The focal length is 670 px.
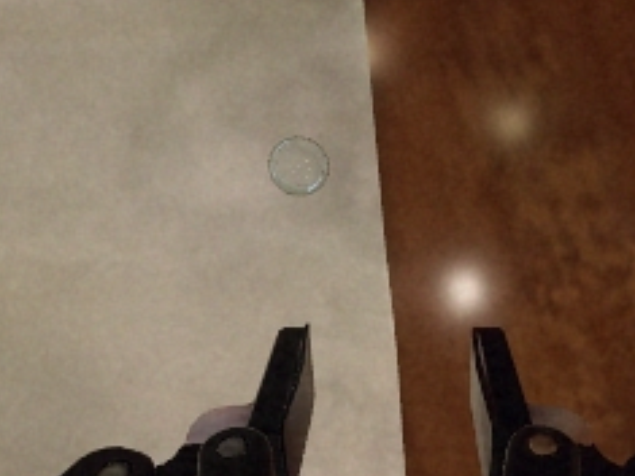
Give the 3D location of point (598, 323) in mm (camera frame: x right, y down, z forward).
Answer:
(92, 28, 210)

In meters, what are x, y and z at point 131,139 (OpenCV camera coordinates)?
(-0.053, -0.029, 0.202)

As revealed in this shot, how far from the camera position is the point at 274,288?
216 millimetres

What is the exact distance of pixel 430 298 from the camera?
214 millimetres

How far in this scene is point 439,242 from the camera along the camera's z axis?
0.21m

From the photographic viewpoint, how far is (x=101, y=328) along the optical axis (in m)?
0.23

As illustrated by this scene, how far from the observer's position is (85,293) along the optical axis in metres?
0.22

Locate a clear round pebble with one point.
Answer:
(303, 160)

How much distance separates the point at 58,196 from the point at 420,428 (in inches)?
5.47

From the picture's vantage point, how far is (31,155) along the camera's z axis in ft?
0.68

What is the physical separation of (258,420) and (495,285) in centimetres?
10.7

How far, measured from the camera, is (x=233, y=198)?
20.6 cm

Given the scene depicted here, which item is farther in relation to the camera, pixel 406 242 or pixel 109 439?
pixel 109 439

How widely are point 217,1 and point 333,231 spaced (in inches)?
2.86

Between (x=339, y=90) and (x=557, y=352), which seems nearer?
(x=339, y=90)

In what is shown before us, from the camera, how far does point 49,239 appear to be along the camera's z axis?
0.714 ft

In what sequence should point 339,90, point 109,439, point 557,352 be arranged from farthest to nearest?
point 109,439 → point 557,352 → point 339,90

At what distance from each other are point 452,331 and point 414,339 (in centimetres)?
1.3
